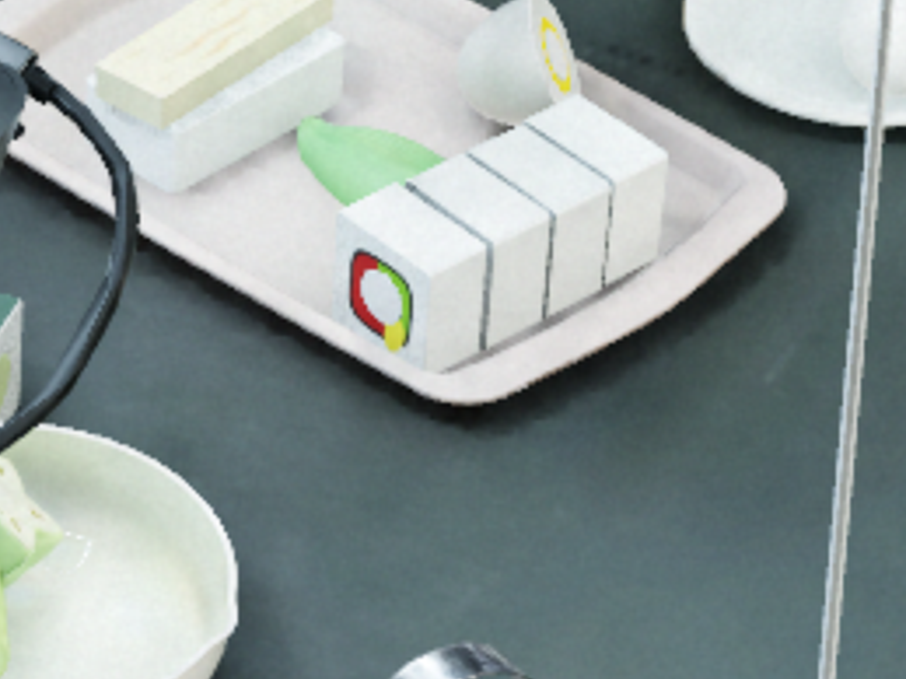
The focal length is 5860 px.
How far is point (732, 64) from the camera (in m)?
1.703
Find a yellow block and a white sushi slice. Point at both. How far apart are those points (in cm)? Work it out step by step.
Yellow block: pixel (260, 29), depth ≈ 164.3 cm
White sushi slice: pixel (480, 215), depth ≈ 157.8 cm
Gap in the image plane ≈ 8.4 cm
Depth gap = 164.3 - 157.8 = 6.5 cm
Distance = sqrt(gap in the image plane^2 + depth gap^2) = sqrt(8.4^2 + 6.5^2) = 10.6 cm
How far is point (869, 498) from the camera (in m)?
1.563
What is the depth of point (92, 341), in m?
1.260
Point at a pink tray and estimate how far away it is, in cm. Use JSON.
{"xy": [729, 197], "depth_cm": 164.7}
